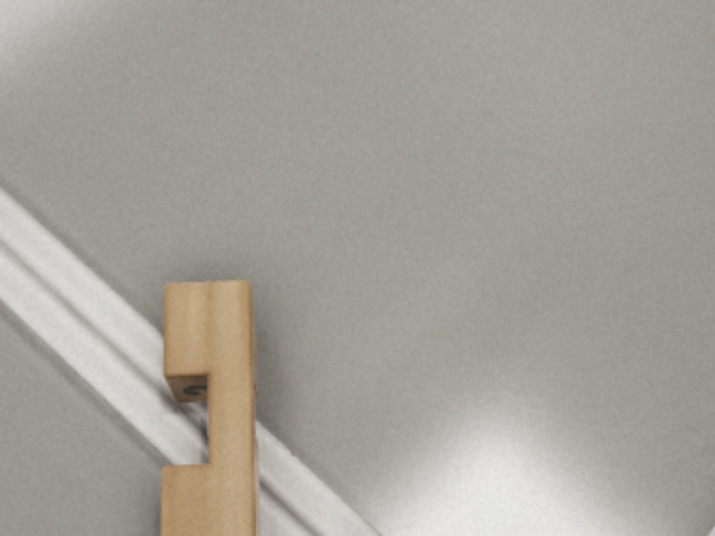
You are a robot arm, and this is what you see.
Along the viewing direction, how far away is the spot at pixel (234, 480)?
[A] 21.4 centimeters [B] 10.3 centimeters
[A] 21.4 centimeters
If I'm looking through this camera, how far away is the light wooden burr stick at (209, 315)?
[A] 23.0 centimeters [B] 14.2 centimeters
[A] 23.0 centimeters
The spot at pixel (190, 339) and the light wooden burr stick at (209, 315): distance, in centimetres?
0.7 centimeters
How far off is the spot at pixel (198, 529) from whoever took this picture?
[A] 4.9 centimeters [B] 21.0 centimeters [C] 2.4 centimeters [D] 10.2 centimeters
[B] 21.0 centimeters
What depth would a depth sensor at the camera report for the spot at pixel (190, 339)?
[A] 22.7 centimeters [B] 33.8 centimeters [C] 10.3 centimeters [D] 15.3 centimeters
[A] 22.7 centimeters
